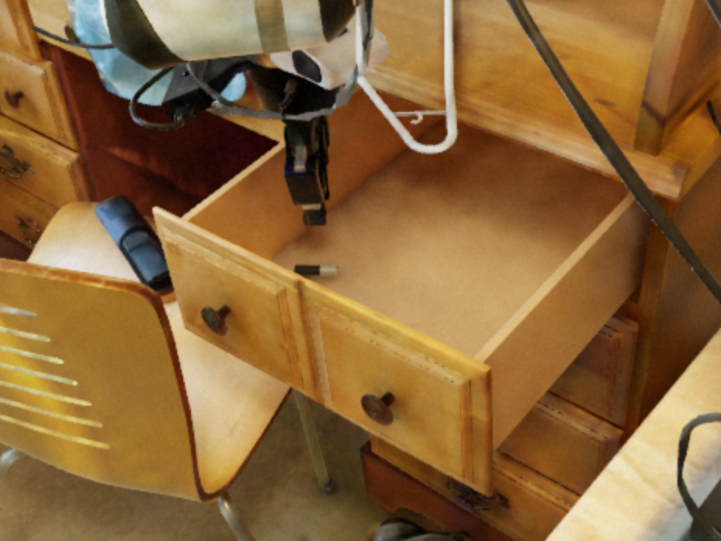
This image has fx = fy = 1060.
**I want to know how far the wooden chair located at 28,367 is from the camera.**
91.9 cm

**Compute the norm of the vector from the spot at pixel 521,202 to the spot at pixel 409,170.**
13.4 cm

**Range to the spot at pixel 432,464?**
88.4 cm

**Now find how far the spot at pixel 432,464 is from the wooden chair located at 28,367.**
36.0 cm

